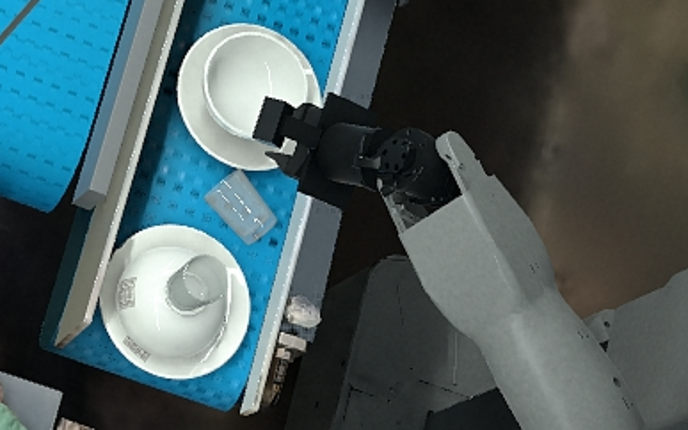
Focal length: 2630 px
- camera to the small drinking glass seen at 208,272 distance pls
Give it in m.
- 2.6 m
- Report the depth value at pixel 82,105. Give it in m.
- 2.7 m
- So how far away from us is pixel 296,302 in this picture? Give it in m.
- 2.7 m
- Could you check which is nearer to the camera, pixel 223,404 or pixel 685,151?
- pixel 223,404
